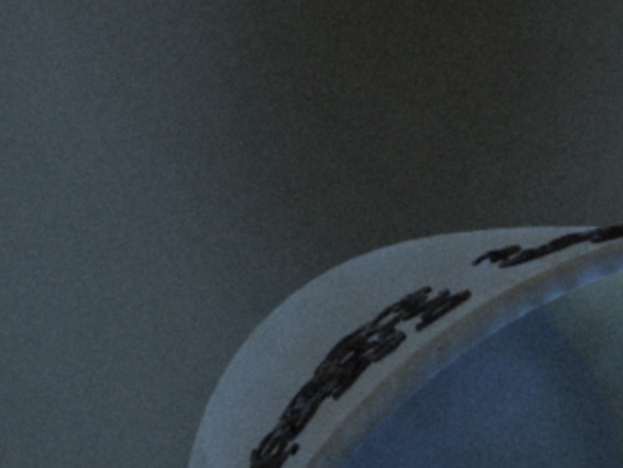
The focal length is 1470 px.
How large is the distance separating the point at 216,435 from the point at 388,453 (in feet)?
0.186

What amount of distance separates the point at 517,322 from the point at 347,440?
0.361 feet

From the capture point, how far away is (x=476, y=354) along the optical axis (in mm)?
199

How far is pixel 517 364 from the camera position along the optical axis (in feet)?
0.656

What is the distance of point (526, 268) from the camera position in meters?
0.103

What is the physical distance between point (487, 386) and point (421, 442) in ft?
0.038

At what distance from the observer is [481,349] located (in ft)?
0.653

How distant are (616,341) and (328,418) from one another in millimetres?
99

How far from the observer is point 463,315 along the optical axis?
3.70 inches

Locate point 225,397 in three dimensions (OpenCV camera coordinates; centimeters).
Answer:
(-0.9, 1.7, 15.4)

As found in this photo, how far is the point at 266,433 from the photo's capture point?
0.118 m

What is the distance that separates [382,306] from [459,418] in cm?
7.9

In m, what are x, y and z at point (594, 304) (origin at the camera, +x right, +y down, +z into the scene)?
(0.035, 0.009, 0.187)

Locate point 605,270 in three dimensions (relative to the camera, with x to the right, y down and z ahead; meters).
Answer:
(0.019, 0.002, 0.094)

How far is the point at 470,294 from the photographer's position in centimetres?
10.3

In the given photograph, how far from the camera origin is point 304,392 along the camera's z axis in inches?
4.53

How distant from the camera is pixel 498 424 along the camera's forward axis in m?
0.199
